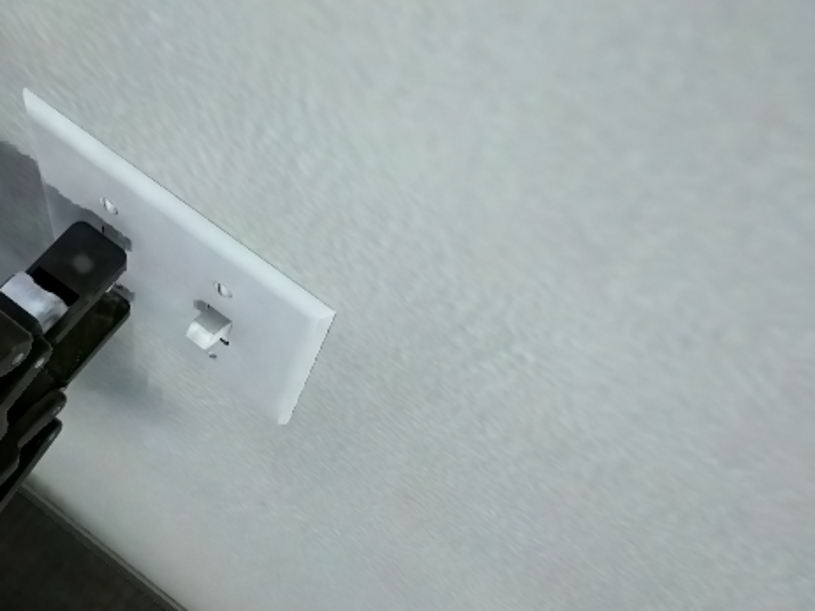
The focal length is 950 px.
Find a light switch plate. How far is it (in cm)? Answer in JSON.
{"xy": [159, 222], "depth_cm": 28.6}
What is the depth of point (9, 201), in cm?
37.9
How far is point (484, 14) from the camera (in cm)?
15.1
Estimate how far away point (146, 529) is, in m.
0.882
